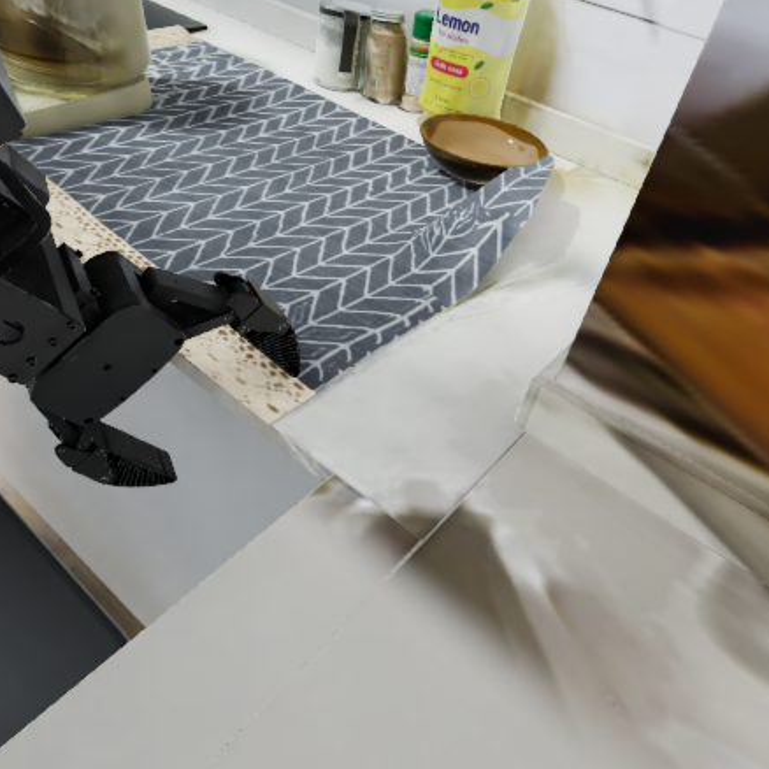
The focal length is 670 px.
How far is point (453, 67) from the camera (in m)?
0.738
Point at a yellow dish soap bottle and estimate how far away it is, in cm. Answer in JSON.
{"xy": [487, 35], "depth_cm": 71.0}
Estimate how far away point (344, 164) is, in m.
0.703
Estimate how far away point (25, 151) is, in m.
0.636
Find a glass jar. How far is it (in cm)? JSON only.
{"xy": [341, 62], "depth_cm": 80.7}
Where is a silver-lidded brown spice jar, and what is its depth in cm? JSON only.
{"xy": [390, 92], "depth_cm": 82.8}
